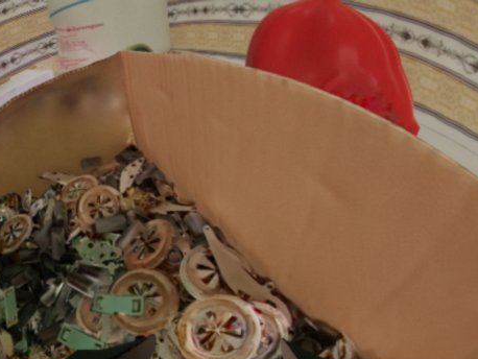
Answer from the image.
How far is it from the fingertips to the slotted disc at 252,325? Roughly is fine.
2 centimetres
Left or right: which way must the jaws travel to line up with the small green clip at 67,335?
Left
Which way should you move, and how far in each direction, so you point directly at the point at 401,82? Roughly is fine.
22 centimetres right, 23 centimetres up
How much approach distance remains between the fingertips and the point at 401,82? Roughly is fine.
14 centimetres
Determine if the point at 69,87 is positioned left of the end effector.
Yes
